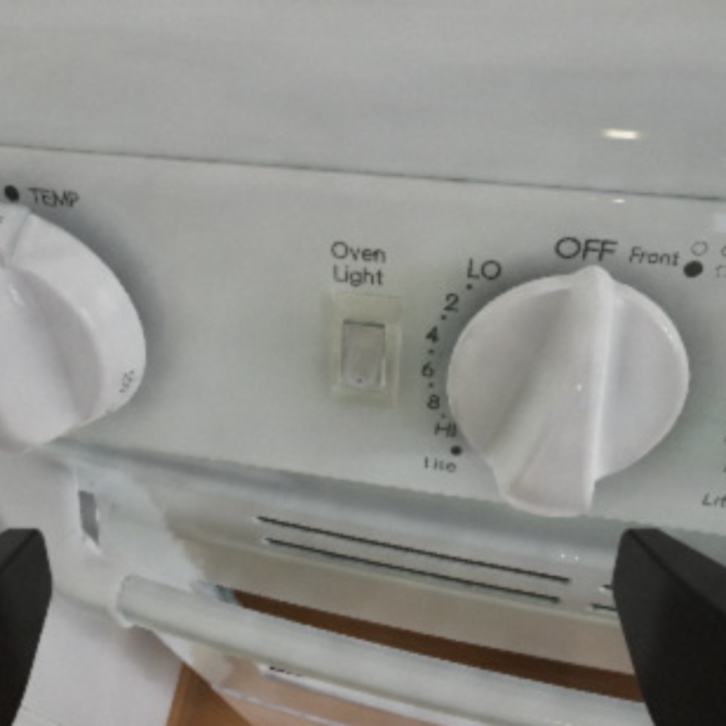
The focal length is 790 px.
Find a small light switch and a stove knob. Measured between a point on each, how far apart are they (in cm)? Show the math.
Small light switch: at (372, 337), depth ≈ 18.8 cm
Stove knob: at (518, 374), depth ≈ 17.0 cm
Gap in the image plane ≈ 3.2 cm
Depth gap = 18.8 - 17.0 = 1.8 cm
Straight-line distance = sqrt(gap in the image plane^2 + depth gap^2) = sqrt(3.2^2 + 1.8^2) = 3.7 cm
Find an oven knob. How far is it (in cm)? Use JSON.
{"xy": [71, 365], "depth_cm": 19.1}
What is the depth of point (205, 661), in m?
0.569
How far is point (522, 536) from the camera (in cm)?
25.0
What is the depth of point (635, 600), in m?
0.099
